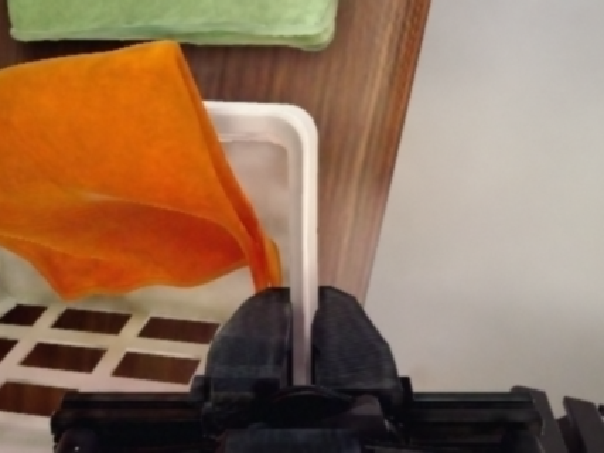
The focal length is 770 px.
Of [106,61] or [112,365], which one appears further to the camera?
[112,365]

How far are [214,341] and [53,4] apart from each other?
0.429 feet

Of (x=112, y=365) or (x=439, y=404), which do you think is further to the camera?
(x=112, y=365)

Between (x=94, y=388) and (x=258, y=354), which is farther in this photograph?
(x=94, y=388)

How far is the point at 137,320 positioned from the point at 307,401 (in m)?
0.124

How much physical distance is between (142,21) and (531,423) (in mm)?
161

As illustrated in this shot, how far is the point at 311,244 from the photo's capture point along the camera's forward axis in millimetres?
175

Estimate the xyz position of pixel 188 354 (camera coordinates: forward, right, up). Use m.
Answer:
(0.240, -0.035, -0.040)

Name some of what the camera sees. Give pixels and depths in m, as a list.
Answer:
- orange towel (84, 156): 0.164 m

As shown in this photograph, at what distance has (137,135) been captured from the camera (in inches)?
6.30

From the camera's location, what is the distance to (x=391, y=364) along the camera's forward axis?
16.1 centimetres

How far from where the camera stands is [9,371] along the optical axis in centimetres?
23.8

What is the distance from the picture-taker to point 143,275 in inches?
9.73

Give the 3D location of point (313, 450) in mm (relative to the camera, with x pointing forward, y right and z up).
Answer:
(135, 2, -40)

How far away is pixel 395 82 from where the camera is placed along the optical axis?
0.777 ft

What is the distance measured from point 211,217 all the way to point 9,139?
0.154 feet

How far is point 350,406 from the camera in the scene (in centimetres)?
14.4

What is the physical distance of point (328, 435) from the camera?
5.50 inches
